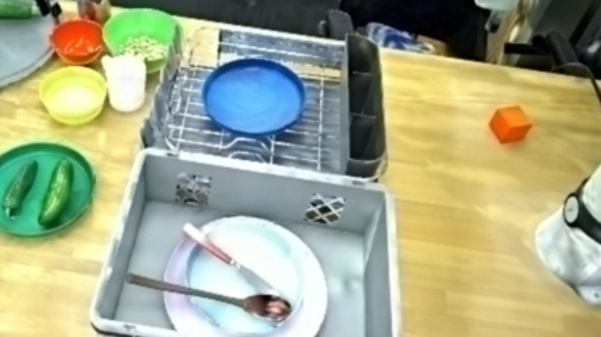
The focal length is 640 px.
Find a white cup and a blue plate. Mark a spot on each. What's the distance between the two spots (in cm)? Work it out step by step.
White cup: pixel (127, 76), depth ≈ 122.5 cm
Blue plate: pixel (235, 104), depth ≈ 113.2 cm
Difference across the image ≈ 21.5 cm
Depth difference = 122.5 - 113.2 = 9.3 cm
Total distance = √(difference across the image² + depth difference²) = √(21.5² + 9.3²) = 23.4 cm
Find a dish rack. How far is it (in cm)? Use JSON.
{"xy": [239, 47], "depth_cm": 123.7}
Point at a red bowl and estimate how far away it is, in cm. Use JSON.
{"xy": [89, 44], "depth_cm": 131.3}
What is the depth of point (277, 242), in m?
1.020
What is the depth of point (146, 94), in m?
1.242
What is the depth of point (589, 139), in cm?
128.2
